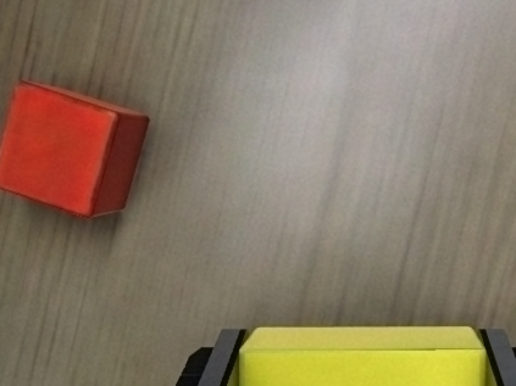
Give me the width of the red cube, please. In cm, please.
3.9
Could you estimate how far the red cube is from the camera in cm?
21.5
